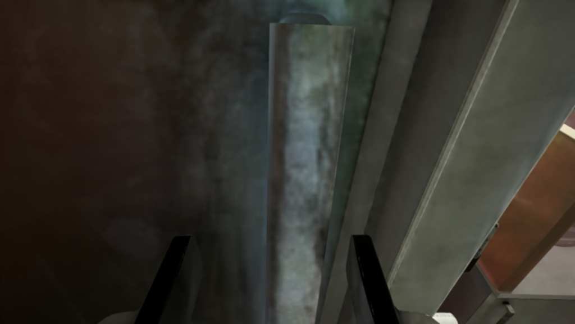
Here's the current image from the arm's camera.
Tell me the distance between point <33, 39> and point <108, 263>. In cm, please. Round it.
About 12 cm.

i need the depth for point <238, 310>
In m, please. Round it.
About 0.19 m.

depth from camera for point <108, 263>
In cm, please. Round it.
About 16 cm.

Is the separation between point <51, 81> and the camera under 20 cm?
Yep.

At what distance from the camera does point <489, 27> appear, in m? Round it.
About 0.08 m.

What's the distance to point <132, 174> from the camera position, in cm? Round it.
About 12 cm.

